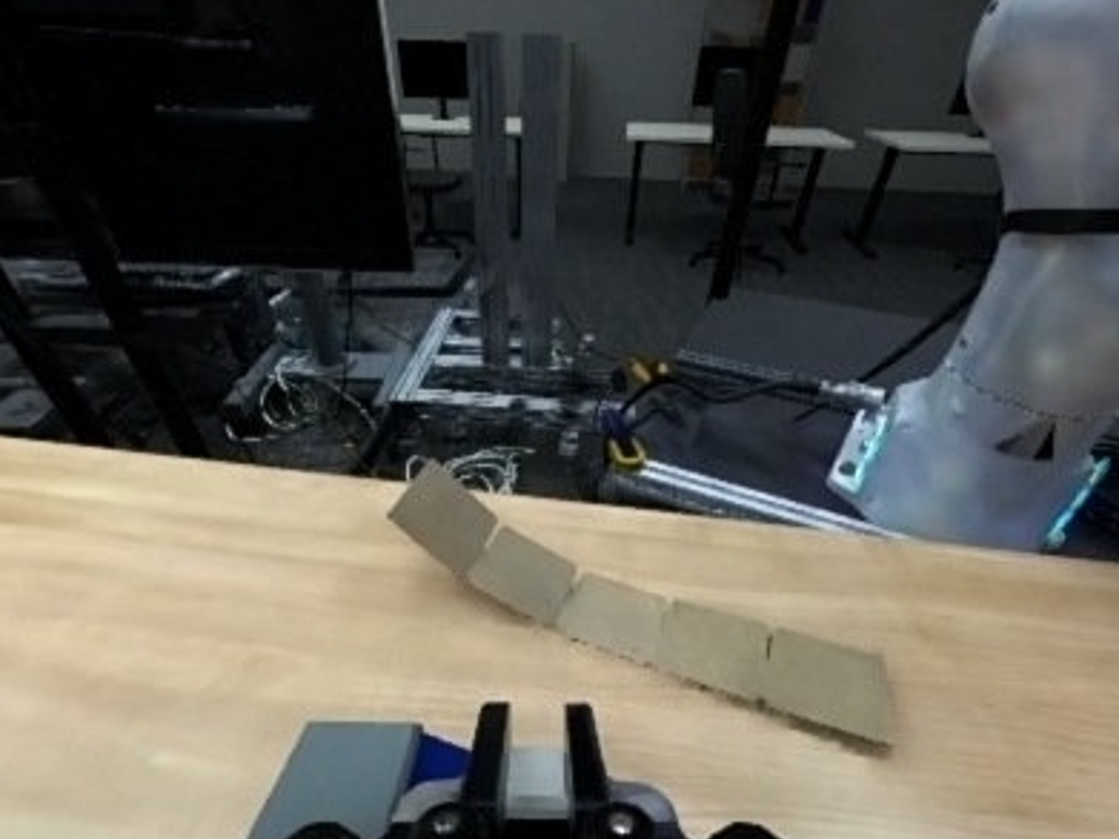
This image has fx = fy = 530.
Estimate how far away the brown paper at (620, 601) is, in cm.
23.8
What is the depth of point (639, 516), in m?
0.333
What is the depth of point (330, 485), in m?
0.349
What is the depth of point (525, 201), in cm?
153.7
